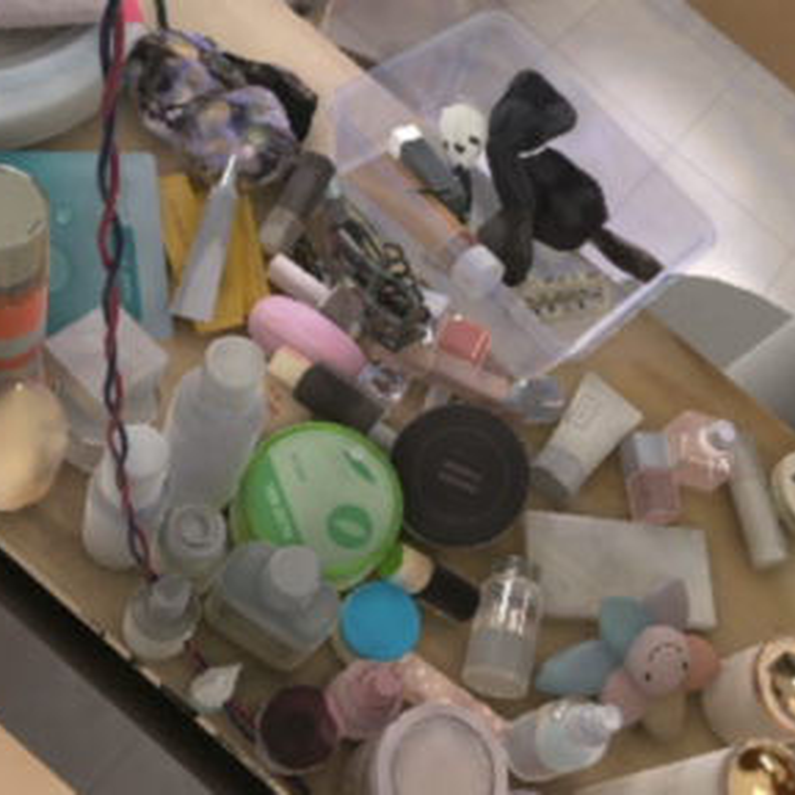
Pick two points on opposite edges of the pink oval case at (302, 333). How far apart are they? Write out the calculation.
Physical span ≈ 7.3 cm
Opposite edges: (248, 320), (358, 348)
Apparent span = √((358 - 248)² + (348 - 320)²) = 114 px
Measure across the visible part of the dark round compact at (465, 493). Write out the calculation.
Physical span ≈ 9.3 cm
Opposite edges: (445, 403), (477, 546)
Apparent span = √((477 - 445)² + (546 - 403)²) = 147 px
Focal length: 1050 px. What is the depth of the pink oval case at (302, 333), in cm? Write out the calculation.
Depth = focal length × physical span / apparent span = 1050 × 7.3 / 114 = 67.2 cm
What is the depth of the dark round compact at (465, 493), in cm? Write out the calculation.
Depth = focal length × physical span / apparent span = 1050 × 9.3 / 147 = 66.4 cm
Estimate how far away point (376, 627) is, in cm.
61.4
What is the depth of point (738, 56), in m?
2.192
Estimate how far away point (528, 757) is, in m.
0.606
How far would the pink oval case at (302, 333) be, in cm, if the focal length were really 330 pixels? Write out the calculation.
Depth = focal length × physical span / apparent span = 330 × 7.3 / 114 = 21.1 cm
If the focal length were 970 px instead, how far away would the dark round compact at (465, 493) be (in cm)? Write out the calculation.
Depth = focal length × physical span / apparent span = 970 × 9.3 / 147 = 61.4 cm
